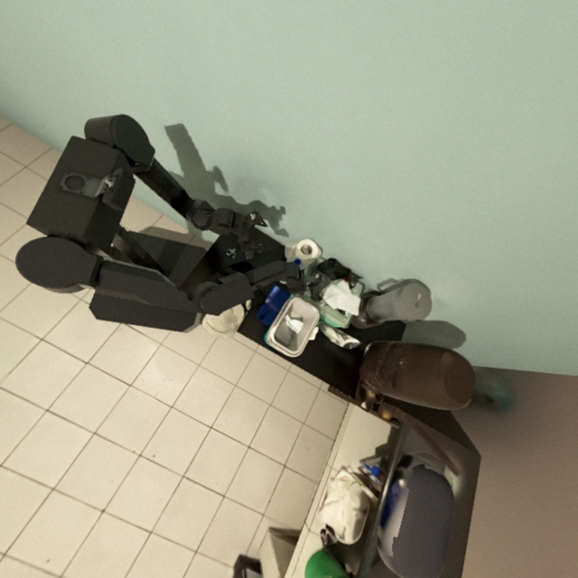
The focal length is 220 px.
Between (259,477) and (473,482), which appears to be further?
(259,477)

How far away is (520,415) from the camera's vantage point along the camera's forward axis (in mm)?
1110

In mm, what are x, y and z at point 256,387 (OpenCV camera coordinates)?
(-247, 763, 1695)

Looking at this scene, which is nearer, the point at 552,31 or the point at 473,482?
the point at 552,31

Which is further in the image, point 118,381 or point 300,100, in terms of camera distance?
point 118,381

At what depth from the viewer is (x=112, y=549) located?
1.292 m

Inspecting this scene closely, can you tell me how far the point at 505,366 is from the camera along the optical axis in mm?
1252

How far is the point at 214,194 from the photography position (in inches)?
45.97

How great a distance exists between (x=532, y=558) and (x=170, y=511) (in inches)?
71.94

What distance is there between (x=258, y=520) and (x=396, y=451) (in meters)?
1.188

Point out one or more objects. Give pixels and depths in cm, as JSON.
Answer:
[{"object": "teal cooler", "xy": [301, 308], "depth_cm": 108.7}, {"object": "white folded sheet", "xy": [340, 293], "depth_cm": 111.0}, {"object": "grey blender", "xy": [358, 319], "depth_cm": 116.9}, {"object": "dark brown container", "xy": [448, 374], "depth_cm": 80.3}, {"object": "white paper towel roll", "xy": [307, 253], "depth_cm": 113.4}, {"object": "crumpled black plastic bag", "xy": [340, 272], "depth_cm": 112.6}]

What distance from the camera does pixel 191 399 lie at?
61.62 inches

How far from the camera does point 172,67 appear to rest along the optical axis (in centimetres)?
66.8

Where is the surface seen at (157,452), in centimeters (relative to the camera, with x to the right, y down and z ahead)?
(-86.6, 108.0, 144.7)

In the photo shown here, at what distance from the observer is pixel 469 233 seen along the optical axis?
67.0cm

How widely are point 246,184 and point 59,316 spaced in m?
1.579

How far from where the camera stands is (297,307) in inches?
43.42

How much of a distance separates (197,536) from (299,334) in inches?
60.63
